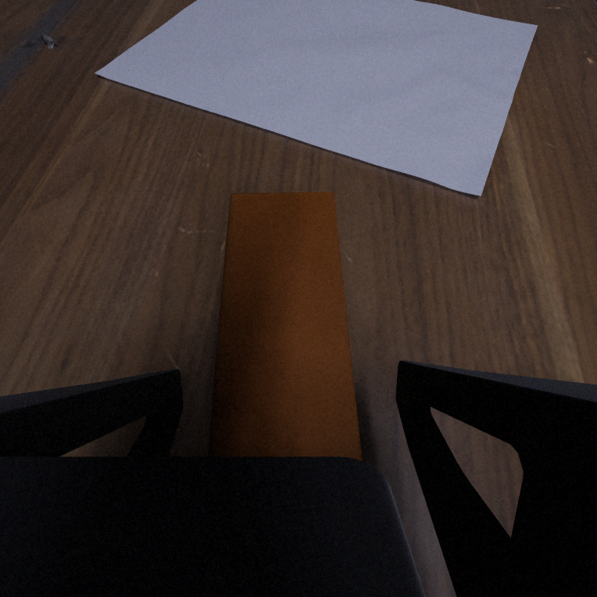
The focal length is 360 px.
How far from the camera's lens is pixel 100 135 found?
9.12 inches

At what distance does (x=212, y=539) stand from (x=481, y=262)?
18.7cm

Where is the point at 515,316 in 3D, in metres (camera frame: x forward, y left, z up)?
(0.168, -0.102, -0.008)

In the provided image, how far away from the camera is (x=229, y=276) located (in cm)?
11.5

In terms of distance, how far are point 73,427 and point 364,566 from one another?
0.193ft

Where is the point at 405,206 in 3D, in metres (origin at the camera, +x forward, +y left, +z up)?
(0.202, -0.060, 0.052)

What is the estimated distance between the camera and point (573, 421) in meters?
0.046

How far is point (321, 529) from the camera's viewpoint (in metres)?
0.029

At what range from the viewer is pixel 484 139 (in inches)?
8.89

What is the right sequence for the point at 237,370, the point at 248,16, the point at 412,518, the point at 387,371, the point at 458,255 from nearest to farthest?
the point at 237,370 → the point at 412,518 → the point at 387,371 → the point at 458,255 → the point at 248,16

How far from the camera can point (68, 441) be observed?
2.48 inches

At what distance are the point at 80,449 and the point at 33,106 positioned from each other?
0.240 m

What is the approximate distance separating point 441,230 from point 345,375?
0.419ft

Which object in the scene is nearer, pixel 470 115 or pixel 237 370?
pixel 237 370

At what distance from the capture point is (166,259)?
18.4 centimetres

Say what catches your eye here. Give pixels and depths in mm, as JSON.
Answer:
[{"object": "white paper", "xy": [337, 76], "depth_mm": 261}, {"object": "brown block", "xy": [294, 243], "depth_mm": 121}]

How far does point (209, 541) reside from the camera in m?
0.029

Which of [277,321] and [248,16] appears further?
[248,16]
